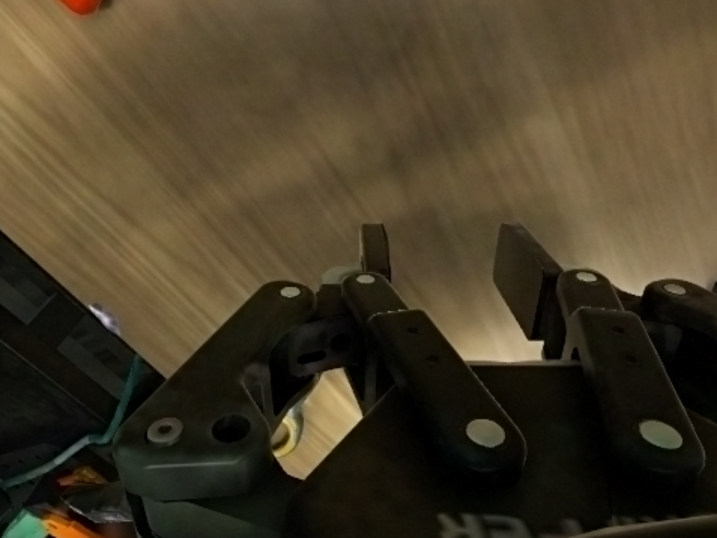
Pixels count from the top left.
what depth is the spot at pixel 66,62 at
I need it in metres. Leave out the unit.
Answer: 0.215
Who is nearer to the camera, the spot at pixel 284,510 or the spot at pixel 36,42?
Answer: spot at pixel 284,510
Between the spot at pixel 356,12 and the spot at pixel 274,262, what's closest to the camera?
Answer: spot at pixel 356,12
Range to the spot at pixel 182,35, in metres? Leave out the unit.
Answer: 0.198
I'd like to know the distance between the spot at pixel 66,62 and the spot at pixel 356,12. I need it in metres. Leave out the unit.
Answer: 0.127
Determine the distance from the spot at pixel 284,510 to the spot at pixel 36,42. I need it in metres. Leave out the unit.
Answer: 0.225
